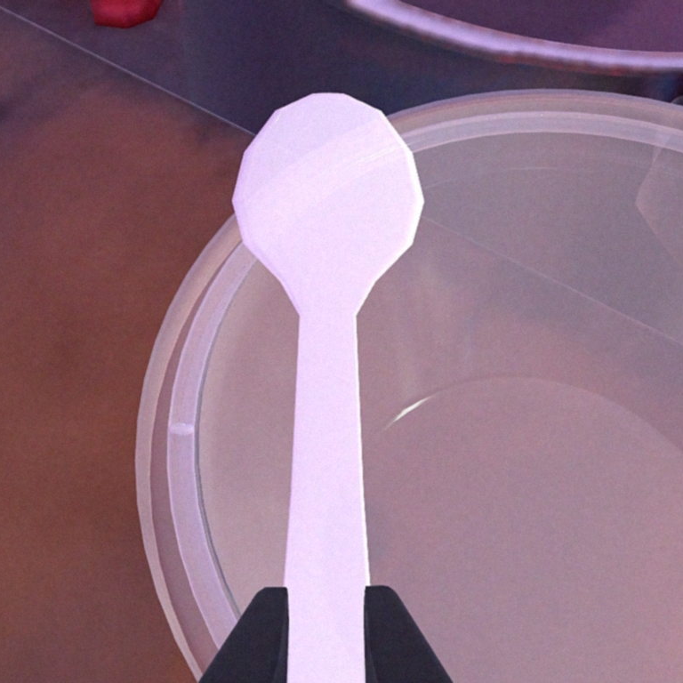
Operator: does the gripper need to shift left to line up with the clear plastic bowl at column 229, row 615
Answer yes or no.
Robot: yes
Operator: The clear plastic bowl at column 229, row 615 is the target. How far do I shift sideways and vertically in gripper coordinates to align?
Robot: left by 14 mm; down by 14 mm
